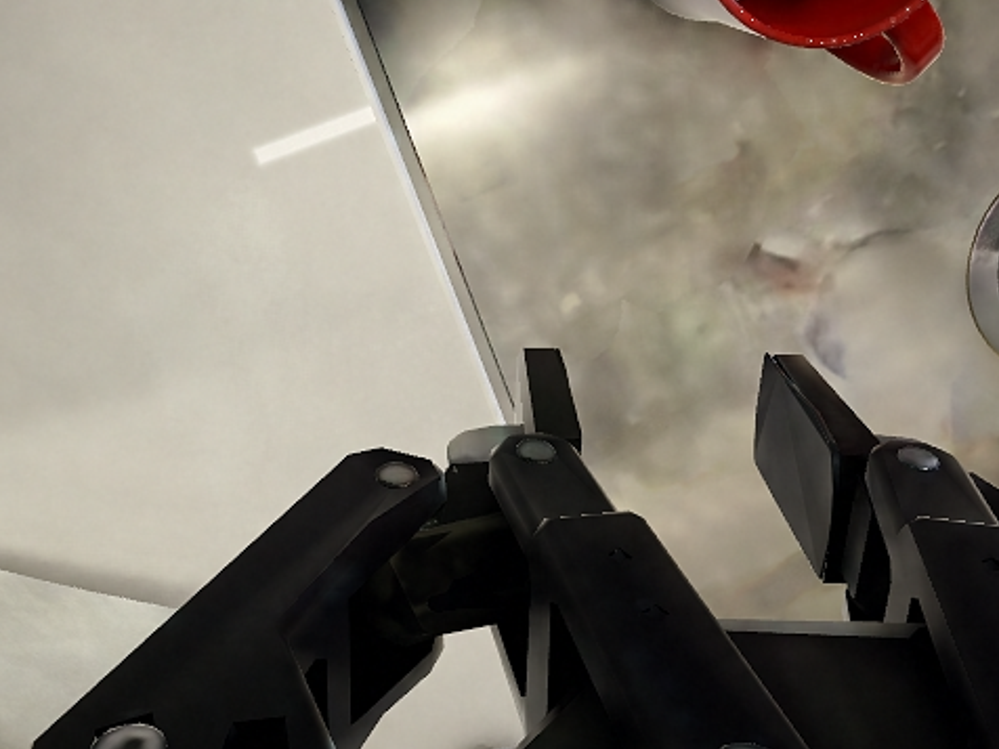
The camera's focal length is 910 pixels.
Relative to the end effector, the point at (97, 456) falls on the left.
In the left-right direction, the point at (213, 481) is displaced from the claw by 0.10 m left.
Along the tool axis, the point at (213, 481) sits beyond the tool tip by 0.06 m.
The approach depth from the fingertips to the point at (97, 456) is about 0.06 m.
In the gripper's frame, the point at (213, 481) sits relative to its pointing line, up or down, at 0.05 m down.
